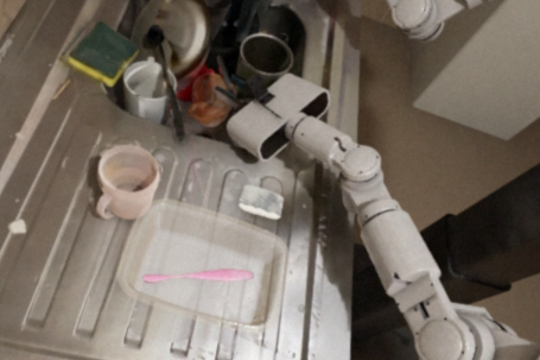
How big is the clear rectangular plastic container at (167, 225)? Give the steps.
Real size ≈ 22.7 cm
Opposite edges: (127, 240), (284, 292)
Apparent size = √((284 − 127)² + (292 − 240)²) = 165 px
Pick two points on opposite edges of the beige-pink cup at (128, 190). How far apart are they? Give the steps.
Real size ≈ 11.2 cm
Opposite edges: (128, 219), (130, 145)
Apparent size = √((130 − 128)² + (219 − 145)²) = 74 px
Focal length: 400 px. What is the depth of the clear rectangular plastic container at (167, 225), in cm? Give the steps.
Distance = focal length × real size / apparent size = 400 × 22.7 / 165 = 55.0 cm
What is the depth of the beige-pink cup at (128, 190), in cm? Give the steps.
Distance = focal length × real size / apparent size = 400 × 11.2 / 74 = 60.5 cm
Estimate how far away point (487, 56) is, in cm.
192.9
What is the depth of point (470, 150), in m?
2.251
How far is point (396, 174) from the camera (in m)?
2.027
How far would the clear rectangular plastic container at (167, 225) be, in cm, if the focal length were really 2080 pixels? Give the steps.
Distance = focal length × real size / apparent size = 2080 × 22.7 / 165 = 286.2 cm
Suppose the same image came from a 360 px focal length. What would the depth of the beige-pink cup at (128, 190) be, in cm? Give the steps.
Distance = focal length × real size / apparent size = 360 × 11.2 / 74 = 54.5 cm
